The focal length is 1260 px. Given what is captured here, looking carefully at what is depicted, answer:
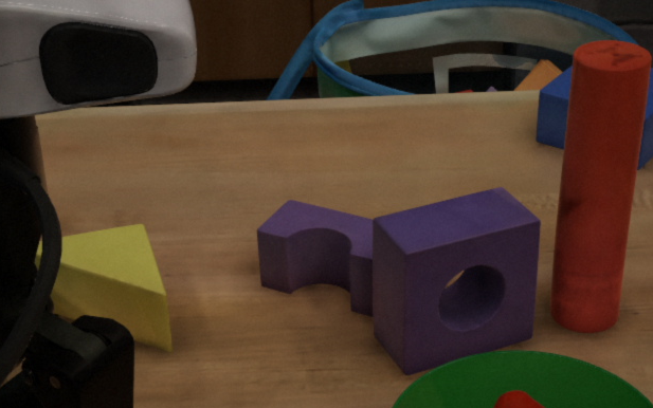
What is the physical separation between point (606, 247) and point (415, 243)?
104mm

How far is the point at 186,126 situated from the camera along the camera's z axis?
0.896 metres

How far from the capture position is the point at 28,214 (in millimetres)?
383

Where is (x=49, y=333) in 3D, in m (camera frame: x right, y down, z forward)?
(-0.085, 0.040, 0.385)

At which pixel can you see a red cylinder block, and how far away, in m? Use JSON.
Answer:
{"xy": [608, 210], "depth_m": 0.632}

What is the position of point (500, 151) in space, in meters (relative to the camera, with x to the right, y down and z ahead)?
(0.116, -0.035, 0.848)

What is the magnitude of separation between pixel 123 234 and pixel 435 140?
0.844 feet

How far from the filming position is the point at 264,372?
0.653 metres

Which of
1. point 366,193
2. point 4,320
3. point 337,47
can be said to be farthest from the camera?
point 337,47

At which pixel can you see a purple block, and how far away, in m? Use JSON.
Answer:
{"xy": [452, 313], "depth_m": 0.659}

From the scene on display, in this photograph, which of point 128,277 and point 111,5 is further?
point 128,277

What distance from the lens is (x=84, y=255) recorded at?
68.3cm

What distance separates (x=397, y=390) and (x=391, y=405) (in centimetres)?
1.2

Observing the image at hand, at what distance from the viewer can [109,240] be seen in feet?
2.278

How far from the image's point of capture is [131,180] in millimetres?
832

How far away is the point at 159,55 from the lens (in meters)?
0.350

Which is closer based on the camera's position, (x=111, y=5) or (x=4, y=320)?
(x=111, y=5)

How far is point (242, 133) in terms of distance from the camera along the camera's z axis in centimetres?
88.3

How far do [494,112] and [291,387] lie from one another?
0.330 meters
